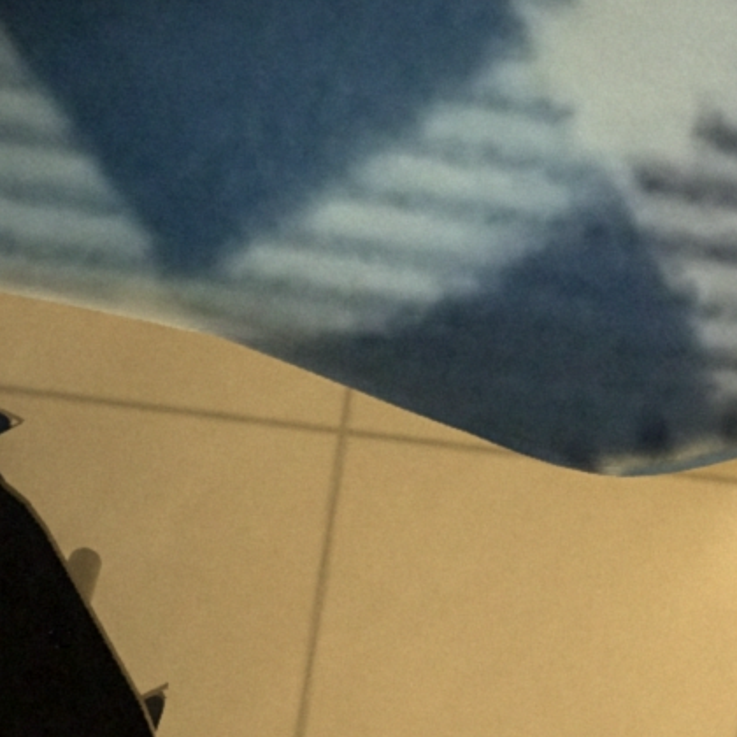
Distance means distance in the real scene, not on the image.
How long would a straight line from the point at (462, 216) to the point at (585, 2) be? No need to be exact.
1 inch.
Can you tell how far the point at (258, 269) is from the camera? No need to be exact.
8 inches.
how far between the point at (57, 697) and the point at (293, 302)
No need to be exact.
28 inches.
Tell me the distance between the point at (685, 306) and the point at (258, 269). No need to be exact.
2 inches.
